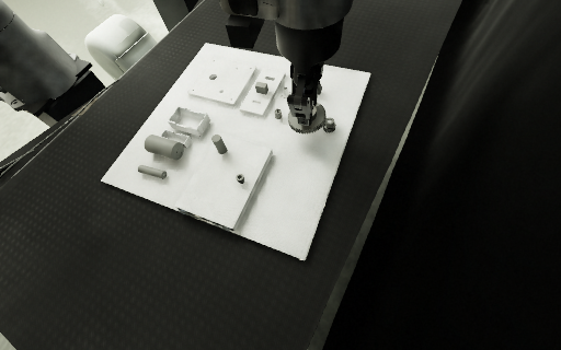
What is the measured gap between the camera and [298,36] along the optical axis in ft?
0.895

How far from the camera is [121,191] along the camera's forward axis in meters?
0.468

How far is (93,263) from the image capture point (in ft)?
1.353

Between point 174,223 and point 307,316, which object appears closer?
point 307,316

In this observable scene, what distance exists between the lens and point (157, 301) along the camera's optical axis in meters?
0.376

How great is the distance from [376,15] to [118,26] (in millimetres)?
661

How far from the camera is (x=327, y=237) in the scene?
393 millimetres

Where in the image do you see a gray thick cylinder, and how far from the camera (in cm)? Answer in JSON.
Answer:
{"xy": [150, 146], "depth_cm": 46.4}

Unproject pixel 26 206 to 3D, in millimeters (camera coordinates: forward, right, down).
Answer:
(475, -449, 55)

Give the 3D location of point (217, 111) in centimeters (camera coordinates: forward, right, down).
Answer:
(52.5, -12.3, -12.5)

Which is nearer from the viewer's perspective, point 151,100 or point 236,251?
point 236,251

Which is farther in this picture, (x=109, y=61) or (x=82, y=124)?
(x=109, y=61)

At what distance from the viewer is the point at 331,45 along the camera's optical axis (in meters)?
0.288

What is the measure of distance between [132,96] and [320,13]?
0.491 meters

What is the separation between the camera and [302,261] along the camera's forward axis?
1.247ft

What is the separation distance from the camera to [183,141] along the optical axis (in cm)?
49.7

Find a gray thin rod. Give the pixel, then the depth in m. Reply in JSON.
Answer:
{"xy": [152, 170], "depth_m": 0.457}

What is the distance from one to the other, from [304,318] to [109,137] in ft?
1.606

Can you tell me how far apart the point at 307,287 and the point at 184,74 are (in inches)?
19.56
